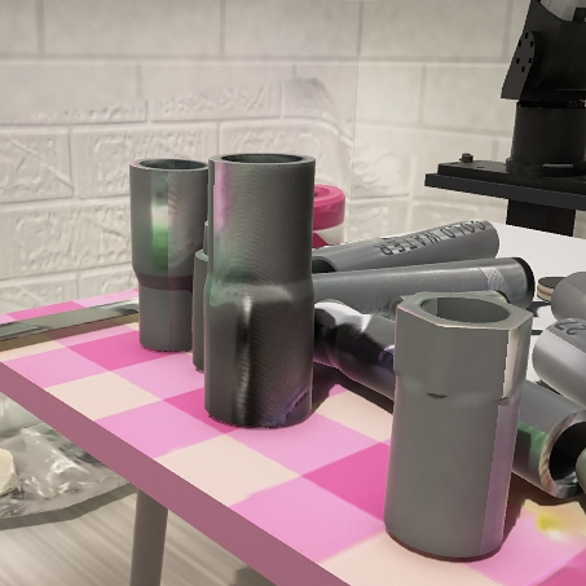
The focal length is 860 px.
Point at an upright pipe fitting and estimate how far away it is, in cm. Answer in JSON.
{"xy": [428, 475], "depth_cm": 21.1}
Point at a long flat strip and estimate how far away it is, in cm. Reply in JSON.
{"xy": [122, 309], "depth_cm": 40.7}
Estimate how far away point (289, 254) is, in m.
0.28
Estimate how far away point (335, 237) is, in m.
1.01
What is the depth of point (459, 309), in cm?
22.4
